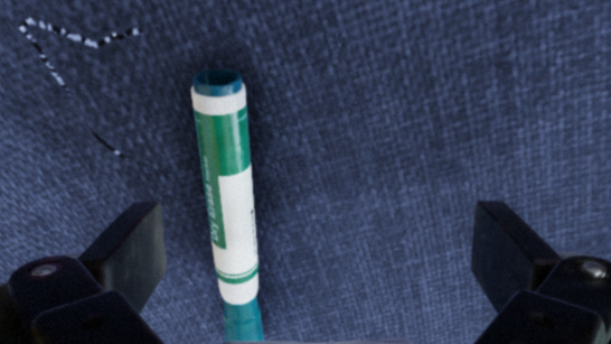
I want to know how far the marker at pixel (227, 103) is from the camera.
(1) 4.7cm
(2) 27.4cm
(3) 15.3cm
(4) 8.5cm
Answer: 3
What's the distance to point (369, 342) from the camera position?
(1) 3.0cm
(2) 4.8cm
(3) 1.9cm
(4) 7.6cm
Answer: 4
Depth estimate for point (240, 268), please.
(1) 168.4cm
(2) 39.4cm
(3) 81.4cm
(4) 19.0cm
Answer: 4
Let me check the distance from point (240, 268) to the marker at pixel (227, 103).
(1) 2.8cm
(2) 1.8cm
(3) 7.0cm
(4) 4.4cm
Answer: 3
